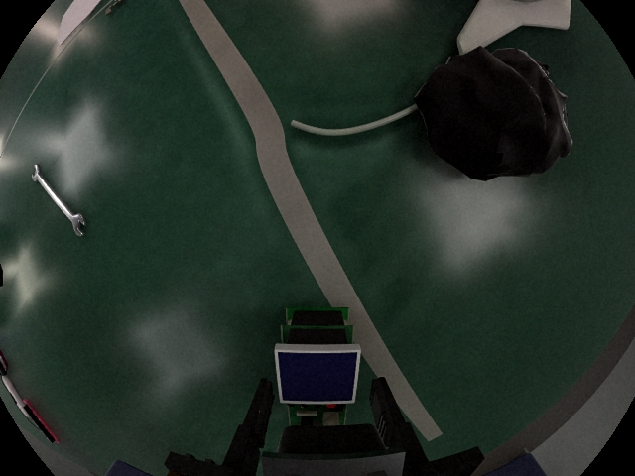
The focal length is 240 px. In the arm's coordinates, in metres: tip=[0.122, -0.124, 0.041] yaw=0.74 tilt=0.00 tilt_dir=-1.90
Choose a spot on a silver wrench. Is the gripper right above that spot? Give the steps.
Silver wrench: pixel (52, 192)
Going straight down, the gripper lands at: (323, 384)
Offset right in the picture: about -0.221 m
Offset up in the picture: about 0.119 m
Picture right, in the arm's axes = (cos(yaw), sin(yaw)) = (cos(0.74), sin(0.74)) = (0.738, 0.674)
Picture up, in the arm's axes = (-sin(yaw), cos(yaw)) = (-0.674, 0.738)
Move = offset right * picture right + offset up * picture up = -0.221 * (0.738, 0.674) + 0.119 * (-0.674, 0.738) = (-0.243, -0.061) m
Goal = tip + move = (0.122, -0.124) + (-0.243, -0.061) = (-0.121, -0.185) m
Length of the move = sqrt((-0.243)^2 + (-0.061)^2) = 0.251 m
Lined up (within 0.02 m)? 0.251 >= 0.02, so no
